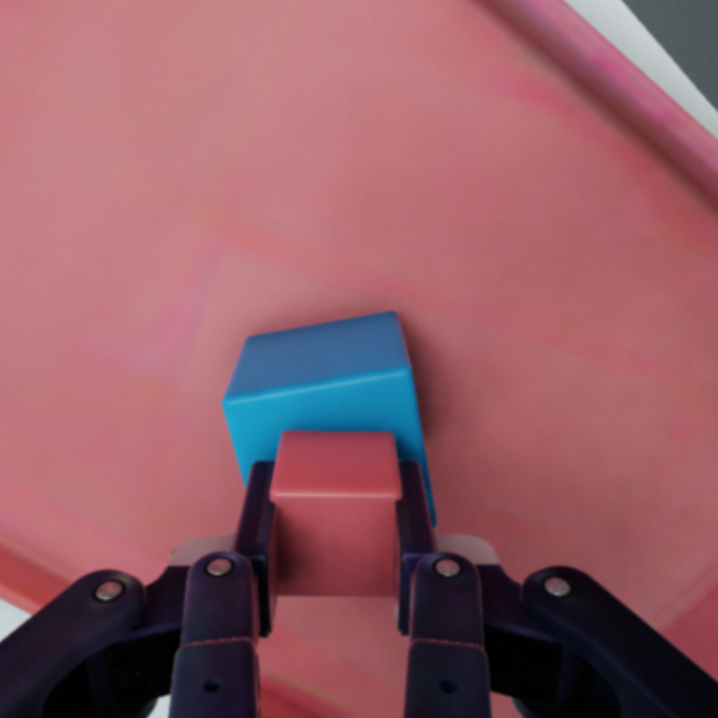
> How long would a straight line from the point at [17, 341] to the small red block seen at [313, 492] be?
approx 0.127m
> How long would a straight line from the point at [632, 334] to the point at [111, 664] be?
approx 0.179m
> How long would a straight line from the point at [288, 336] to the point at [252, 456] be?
approx 0.045m
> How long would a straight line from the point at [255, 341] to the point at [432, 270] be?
approx 0.059m
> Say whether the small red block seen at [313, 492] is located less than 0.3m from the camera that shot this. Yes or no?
yes
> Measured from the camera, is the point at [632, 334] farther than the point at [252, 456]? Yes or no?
yes
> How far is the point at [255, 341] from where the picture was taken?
Somewhere near 0.208m.
